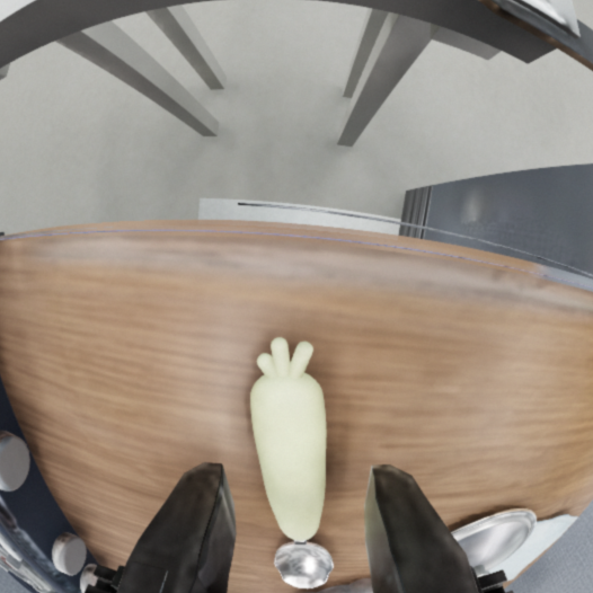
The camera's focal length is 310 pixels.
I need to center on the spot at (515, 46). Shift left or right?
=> right
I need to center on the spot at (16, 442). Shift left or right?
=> left
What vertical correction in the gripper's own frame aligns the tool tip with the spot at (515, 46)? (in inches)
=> up by 6.6 inches
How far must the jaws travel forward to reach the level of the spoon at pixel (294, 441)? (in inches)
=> approx. 0.3 inches
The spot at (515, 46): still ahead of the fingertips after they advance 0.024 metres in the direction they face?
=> yes
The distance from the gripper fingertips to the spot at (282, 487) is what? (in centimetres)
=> approx. 1.2 centimetres
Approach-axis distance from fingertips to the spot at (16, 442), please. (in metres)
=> approx. 0.005 metres
